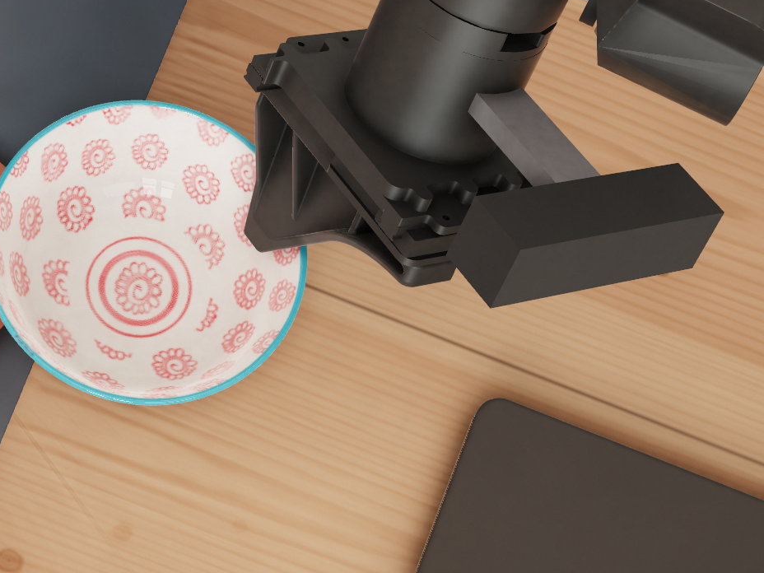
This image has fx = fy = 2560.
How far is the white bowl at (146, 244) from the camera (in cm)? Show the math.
True size ≈ 11.9 cm
Opposite edges: (67, 115), (211, 394)
Size in the image = sqrt((211 - 67)^2 + (394 - 115)^2) = 314 px
Depth = focal length * true size / size in the image = 2560 * 11.9 / 314 = 97.0 cm
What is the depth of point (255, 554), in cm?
95.9
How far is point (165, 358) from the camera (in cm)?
96.4
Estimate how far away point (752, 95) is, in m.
1.038
